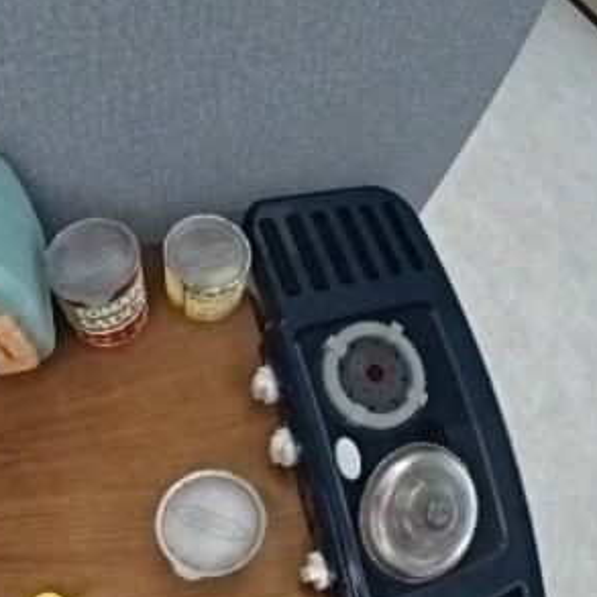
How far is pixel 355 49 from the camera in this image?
0.28m

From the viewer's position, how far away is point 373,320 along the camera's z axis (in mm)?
357

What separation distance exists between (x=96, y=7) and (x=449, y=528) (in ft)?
1.22

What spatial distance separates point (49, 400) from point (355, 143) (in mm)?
320

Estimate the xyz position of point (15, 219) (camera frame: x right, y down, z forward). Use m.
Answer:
(-0.169, -0.053, 0.245)

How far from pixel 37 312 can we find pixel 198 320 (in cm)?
13.8

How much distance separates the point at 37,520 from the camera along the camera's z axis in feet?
0.88

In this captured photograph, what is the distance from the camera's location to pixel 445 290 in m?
0.39

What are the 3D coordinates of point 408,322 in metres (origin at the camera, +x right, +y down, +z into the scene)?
(0.088, 0.018, 0.366)

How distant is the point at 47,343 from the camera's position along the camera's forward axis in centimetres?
28.4

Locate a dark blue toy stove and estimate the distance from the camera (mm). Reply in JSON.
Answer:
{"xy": [353, 253], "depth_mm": 380}

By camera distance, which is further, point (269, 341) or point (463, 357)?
point (463, 357)

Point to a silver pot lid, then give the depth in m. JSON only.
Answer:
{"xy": [418, 530], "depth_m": 0.270}

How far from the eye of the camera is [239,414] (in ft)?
1.12

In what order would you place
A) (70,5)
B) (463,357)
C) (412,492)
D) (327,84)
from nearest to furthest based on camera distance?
(70,5) < (412,492) < (327,84) < (463,357)

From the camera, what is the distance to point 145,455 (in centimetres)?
31.0

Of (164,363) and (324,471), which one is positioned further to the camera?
(164,363)

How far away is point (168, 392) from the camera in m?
0.34

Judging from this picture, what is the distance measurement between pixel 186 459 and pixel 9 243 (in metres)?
0.20
